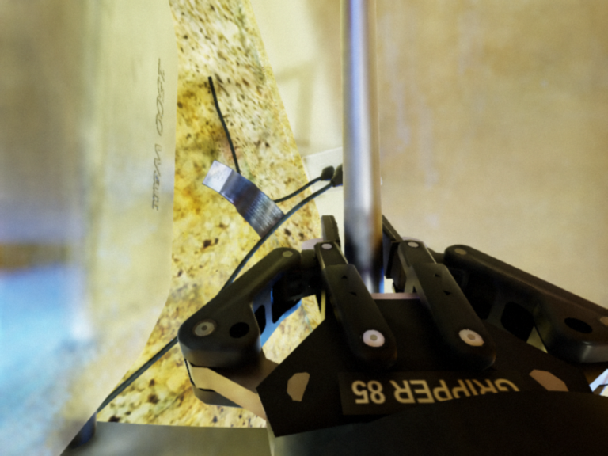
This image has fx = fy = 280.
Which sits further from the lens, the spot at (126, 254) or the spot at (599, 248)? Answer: Probably the spot at (599, 248).
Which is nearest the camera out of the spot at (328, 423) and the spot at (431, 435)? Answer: The spot at (431, 435) is nearer the lens.
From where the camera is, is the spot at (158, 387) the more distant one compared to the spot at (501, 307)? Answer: yes
